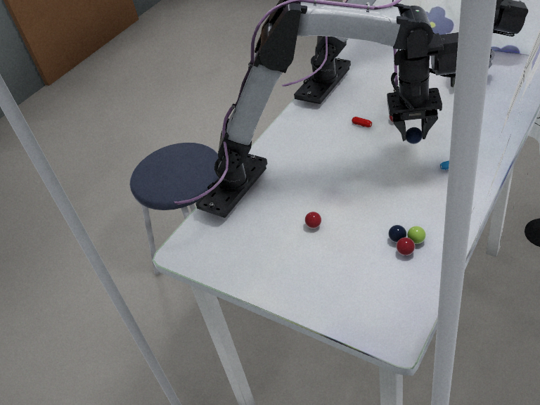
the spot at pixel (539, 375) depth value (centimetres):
169
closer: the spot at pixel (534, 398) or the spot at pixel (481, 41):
spot at pixel (481, 41)
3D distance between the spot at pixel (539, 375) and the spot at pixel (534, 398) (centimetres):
8
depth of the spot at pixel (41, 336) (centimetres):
207
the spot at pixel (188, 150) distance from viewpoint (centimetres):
198
